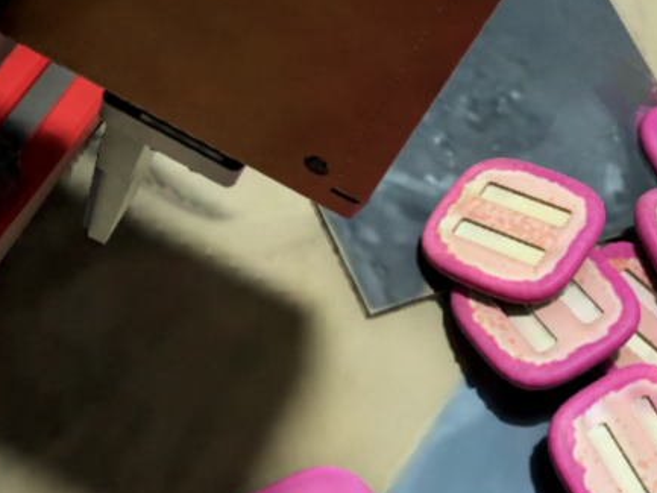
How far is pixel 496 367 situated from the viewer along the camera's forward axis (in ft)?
0.89

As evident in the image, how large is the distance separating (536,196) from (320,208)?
0.179 ft

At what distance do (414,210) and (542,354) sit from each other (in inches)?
2.13

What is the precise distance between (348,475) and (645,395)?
0.07 m

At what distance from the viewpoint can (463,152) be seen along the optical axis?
312 millimetres

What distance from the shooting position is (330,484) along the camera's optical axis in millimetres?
254

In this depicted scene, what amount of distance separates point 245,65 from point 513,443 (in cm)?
14.4

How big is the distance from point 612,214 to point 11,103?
0.16 meters

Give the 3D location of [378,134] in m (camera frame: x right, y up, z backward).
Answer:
(0.007, 0.017, -0.169)

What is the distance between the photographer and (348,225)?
292mm

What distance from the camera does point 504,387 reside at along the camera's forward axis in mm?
284

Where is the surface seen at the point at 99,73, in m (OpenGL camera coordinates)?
(-0.037, 0.028, -0.186)

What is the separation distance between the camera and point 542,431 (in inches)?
11.09

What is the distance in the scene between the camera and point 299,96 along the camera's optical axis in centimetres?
17.0

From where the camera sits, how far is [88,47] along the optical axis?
18.1cm

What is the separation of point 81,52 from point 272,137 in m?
0.03

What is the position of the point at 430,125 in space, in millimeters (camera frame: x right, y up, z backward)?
(28, 33, -313)

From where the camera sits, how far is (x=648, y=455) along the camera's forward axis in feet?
0.87
